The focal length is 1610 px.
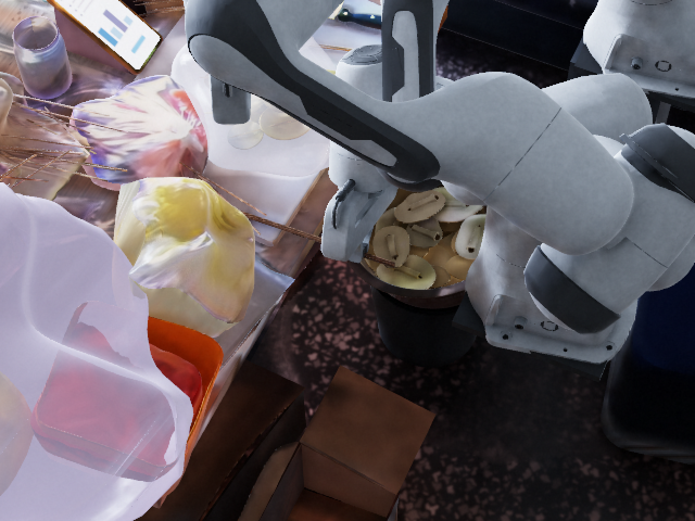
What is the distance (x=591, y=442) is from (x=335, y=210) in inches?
27.92

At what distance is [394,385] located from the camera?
8.340ft

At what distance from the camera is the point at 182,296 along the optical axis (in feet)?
6.562

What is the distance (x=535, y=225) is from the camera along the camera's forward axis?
142.5 centimetres

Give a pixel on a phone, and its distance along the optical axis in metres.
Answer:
(139, 36), 2.325 metres

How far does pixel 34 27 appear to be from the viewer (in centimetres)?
227.8

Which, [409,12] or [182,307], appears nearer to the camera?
[409,12]

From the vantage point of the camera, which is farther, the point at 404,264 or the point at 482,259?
the point at 404,264

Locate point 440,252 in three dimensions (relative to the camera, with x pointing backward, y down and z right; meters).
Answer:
(-2.406, -0.012, 0.139)

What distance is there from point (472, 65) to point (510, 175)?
150.2 cm

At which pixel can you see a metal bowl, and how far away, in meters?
[421, 296], 2.268 meters

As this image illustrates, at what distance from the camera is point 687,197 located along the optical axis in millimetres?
1476

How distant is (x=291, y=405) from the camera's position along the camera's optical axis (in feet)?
7.802

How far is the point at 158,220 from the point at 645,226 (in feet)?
2.396

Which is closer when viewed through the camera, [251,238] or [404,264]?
[251,238]

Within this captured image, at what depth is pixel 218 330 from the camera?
2053mm

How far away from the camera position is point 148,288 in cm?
197.9

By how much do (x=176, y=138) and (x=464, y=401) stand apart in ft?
2.182

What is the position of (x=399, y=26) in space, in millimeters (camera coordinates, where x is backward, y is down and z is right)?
(-1870, -271, 60)
